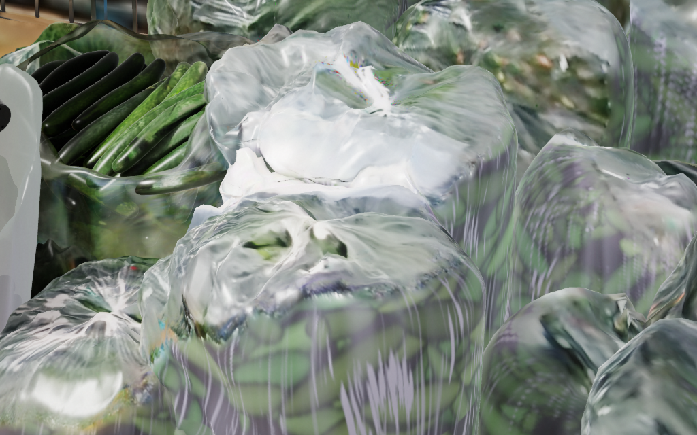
Q1. So how far away from us is point (6, 428) in this picture?
A1. 11.4ft

Q2. how far between point (272, 39) and point (6, 428)
A2. 3.0ft

Q3. Depth-wise, which is further back, point (371, 211) or point (513, 22)?
A3. Point (513, 22)

Q4. farther from camera: point (272, 39) or point (276, 425)?
A4. Point (272, 39)

Q5. In this picture, how far from the camera is point (372, 273)?
A5. 10.9ft

